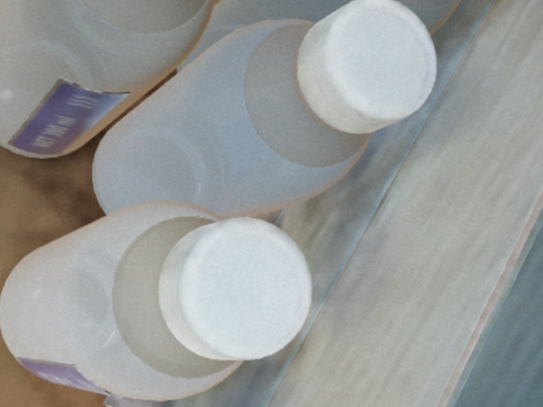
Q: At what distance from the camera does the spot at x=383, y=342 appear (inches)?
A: From the viewpoint of this photo, the spot at x=383, y=342 is 8.7 in away.
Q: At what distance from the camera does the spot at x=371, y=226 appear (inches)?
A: From the viewpoint of this photo, the spot at x=371, y=226 is 10.6 in away.
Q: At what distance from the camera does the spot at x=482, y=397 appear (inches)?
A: From the viewpoint of this photo, the spot at x=482, y=397 is 6.9 in away.
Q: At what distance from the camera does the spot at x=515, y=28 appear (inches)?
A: From the viewpoint of this photo, the spot at x=515, y=28 is 10.7 in away.
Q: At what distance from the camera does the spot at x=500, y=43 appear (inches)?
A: From the viewpoint of this photo, the spot at x=500, y=43 is 10.8 in away.
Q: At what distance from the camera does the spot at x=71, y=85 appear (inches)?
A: From the viewpoint of this photo, the spot at x=71, y=85 is 11.0 in away.
